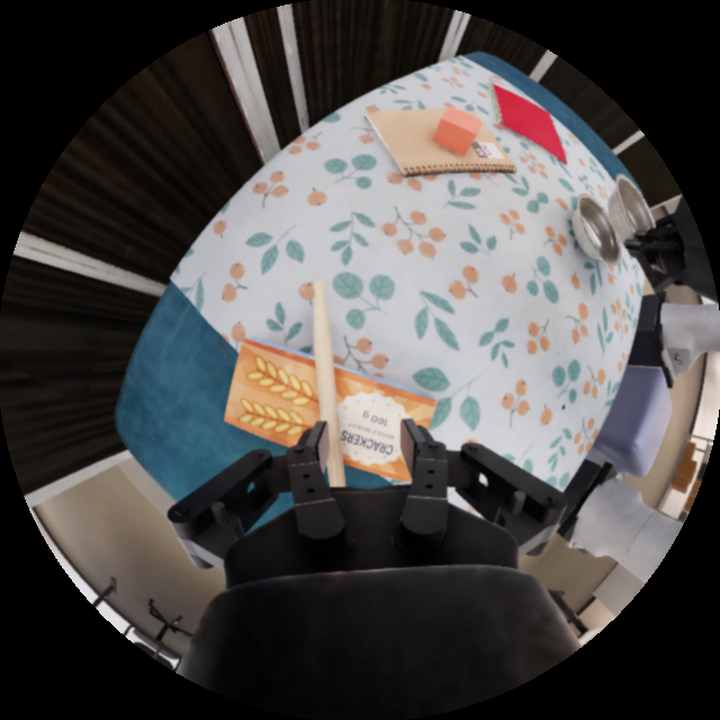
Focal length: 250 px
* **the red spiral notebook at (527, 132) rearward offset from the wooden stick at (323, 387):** 51 mm
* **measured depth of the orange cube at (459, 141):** 232 mm
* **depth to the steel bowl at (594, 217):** 256 mm
